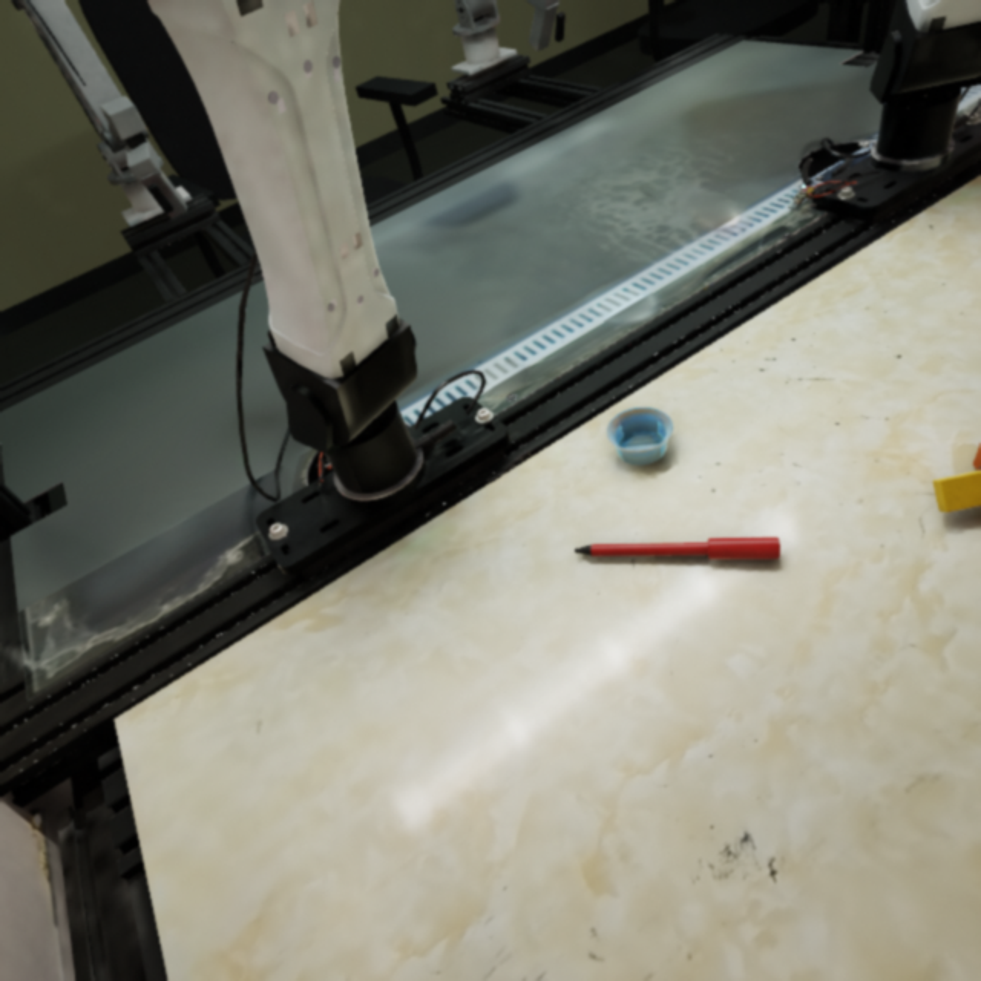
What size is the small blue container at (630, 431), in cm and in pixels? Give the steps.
Physical span ≈ 4.5 cm
Edges: (606, 436), (669, 436)
Apparent span = 669 - 606 = 63 px
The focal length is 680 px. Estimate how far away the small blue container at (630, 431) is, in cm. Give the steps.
Depth = focal length · physical span / apparent span = 680 · 4.5 / 63 = 48.6 cm
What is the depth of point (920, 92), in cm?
62.0
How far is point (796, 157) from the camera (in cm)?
77.4
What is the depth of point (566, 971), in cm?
30.5
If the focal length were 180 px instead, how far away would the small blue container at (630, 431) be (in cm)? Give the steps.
Depth = focal length · physical span / apparent span = 180 · 4.5 / 63 = 12.9 cm
